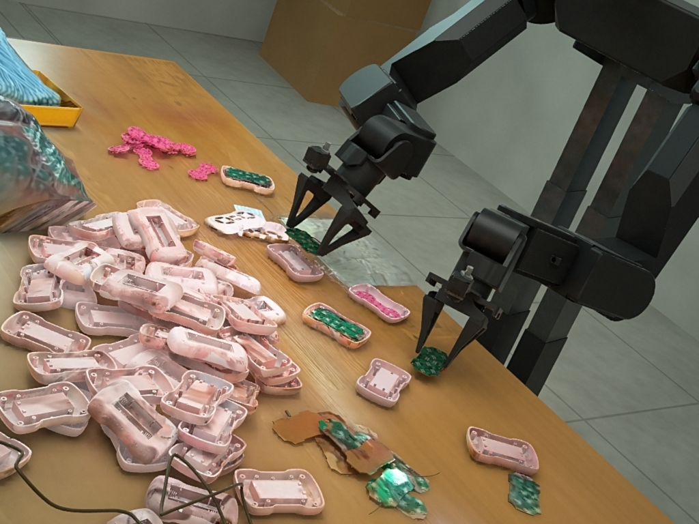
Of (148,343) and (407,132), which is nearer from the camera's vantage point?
(148,343)

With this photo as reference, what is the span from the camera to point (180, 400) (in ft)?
3.516

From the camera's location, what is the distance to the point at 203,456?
41.23 inches

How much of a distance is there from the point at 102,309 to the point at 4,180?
20.7cm

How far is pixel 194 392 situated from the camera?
3.587 feet

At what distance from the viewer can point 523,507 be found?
1212mm

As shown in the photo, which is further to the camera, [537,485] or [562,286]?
[562,286]

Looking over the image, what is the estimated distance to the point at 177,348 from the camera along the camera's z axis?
113.6 cm

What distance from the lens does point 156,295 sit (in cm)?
120.2

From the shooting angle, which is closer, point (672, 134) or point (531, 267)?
point (531, 267)

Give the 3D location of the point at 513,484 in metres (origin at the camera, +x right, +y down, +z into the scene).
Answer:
(0.190, 0.257, 1.248)

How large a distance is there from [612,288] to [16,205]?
825 mm

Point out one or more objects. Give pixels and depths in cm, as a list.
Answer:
- pink housing [227, 178]: 172.0 cm
- heaped housing [198, 391]: 109.7 cm
- green circuit board [437, 360]: 141.7 cm

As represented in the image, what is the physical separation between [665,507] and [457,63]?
5.153ft

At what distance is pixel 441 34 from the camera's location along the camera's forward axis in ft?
5.851

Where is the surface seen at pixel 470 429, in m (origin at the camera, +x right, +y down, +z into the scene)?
(0.146, 0.202, 1.302)

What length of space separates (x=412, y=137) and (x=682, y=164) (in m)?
0.409

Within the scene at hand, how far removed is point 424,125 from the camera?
1577mm
